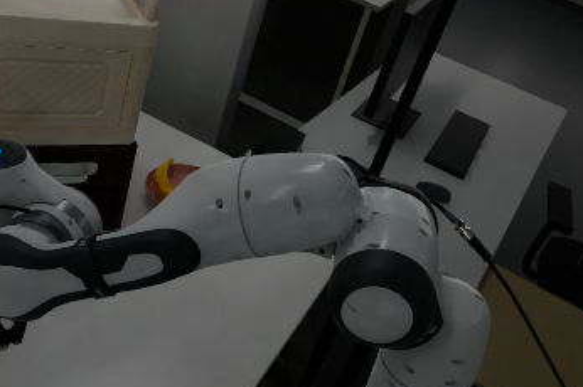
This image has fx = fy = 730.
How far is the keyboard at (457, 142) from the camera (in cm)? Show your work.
Real size ≈ 12.8 cm
Edges: (440, 134), (476, 152)
Apparent size = √((476 − 440)² + (152 − 134)²) = 40 px
Depth = focal length × real size / apparent size = 730 × 12.8 / 40 = 233.6 cm
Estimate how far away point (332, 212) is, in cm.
72.4
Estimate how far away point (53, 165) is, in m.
1.316
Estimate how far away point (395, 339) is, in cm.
70.4
